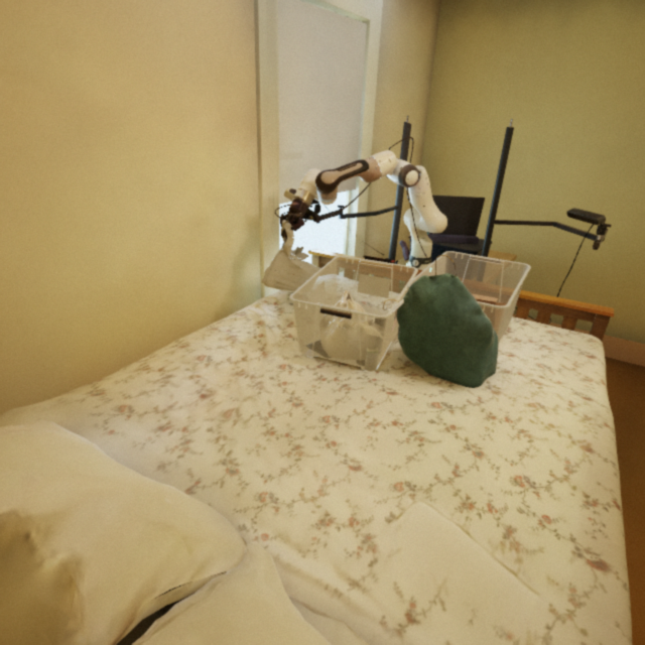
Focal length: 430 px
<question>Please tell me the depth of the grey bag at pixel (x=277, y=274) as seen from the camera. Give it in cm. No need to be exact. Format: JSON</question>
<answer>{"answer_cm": 194}</answer>
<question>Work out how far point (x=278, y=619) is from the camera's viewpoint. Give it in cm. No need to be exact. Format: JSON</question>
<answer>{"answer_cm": 67}</answer>
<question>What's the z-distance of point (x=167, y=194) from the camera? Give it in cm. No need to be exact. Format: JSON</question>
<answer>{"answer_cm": 176}</answer>
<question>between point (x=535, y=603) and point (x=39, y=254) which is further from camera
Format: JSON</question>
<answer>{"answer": "point (x=39, y=254)"}</answer>
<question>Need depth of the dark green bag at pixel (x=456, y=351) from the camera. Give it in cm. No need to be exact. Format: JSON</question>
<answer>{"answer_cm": 147}</answer>
